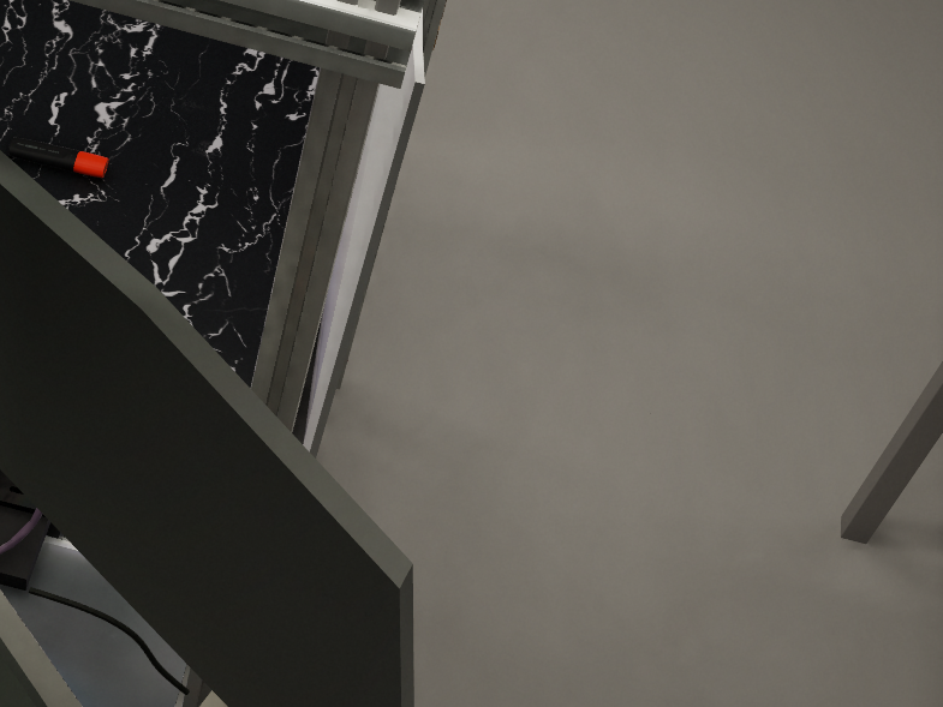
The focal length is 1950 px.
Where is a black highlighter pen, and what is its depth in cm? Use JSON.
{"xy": [67, 157], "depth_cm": 208.8}
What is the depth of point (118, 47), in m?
2.230
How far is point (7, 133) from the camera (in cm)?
211.9
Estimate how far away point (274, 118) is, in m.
2.196
